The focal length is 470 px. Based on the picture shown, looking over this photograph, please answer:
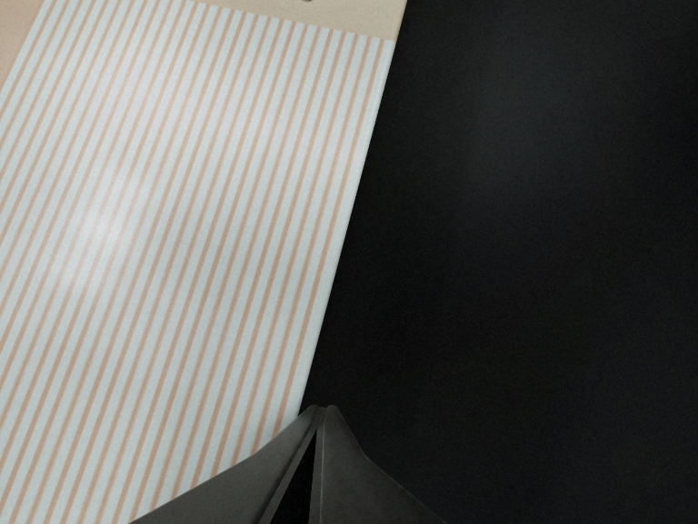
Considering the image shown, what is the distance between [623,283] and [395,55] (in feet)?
0.327

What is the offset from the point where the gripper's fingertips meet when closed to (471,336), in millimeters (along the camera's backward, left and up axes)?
(-32, -40, 13)

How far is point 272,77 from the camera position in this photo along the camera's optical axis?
0.348 ft

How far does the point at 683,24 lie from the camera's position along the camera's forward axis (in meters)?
0.157

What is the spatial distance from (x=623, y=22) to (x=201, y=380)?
0.171 metres

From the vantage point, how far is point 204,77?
10.6cm

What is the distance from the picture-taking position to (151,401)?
9.0 cm

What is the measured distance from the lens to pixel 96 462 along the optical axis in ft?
0.286

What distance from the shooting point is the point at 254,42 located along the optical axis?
109 millimetres

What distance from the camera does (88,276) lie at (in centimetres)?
9.6

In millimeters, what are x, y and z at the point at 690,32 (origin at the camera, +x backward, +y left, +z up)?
(-156, -112, 76)

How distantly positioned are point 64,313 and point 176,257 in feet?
0.080

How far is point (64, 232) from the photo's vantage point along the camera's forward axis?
0.098m

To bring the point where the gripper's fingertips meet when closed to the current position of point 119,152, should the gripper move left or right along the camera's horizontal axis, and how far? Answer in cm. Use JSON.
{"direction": "left", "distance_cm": 4.4}

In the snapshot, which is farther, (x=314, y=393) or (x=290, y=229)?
(x=314, y=393)

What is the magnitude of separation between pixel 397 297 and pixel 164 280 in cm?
6.6

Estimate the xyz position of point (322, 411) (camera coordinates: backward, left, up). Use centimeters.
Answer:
(-9.3, 0.5, -2.9)

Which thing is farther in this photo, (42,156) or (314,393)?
(314,393)

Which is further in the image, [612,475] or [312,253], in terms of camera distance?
[612,475]

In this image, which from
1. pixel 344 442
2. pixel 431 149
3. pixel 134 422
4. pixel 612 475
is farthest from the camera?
pixel 431 149

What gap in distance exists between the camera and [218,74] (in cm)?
10.7

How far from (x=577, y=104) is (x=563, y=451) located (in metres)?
0.105

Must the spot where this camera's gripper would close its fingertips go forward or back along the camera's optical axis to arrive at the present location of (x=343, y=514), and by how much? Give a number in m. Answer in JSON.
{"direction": "back", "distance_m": 0.059}

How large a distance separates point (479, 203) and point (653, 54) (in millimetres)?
79

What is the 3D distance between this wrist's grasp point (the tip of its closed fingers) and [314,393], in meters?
0.029

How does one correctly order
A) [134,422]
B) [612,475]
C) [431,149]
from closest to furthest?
1. [134,422]
2. [612,475]
3. [431,149]

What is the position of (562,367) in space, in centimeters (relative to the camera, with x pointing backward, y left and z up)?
(-13.1, -5.9, -2.9)
